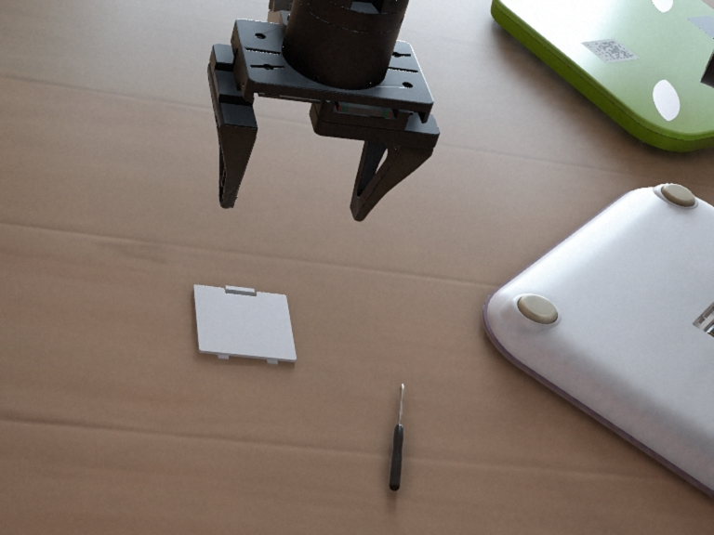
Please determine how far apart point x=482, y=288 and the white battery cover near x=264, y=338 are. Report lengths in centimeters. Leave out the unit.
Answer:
17.7
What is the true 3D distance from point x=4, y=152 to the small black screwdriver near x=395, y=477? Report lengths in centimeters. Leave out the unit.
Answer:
35.1
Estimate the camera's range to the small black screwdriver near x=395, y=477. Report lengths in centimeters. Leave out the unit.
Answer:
76.2
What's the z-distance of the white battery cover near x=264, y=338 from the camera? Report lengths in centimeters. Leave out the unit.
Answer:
83.1
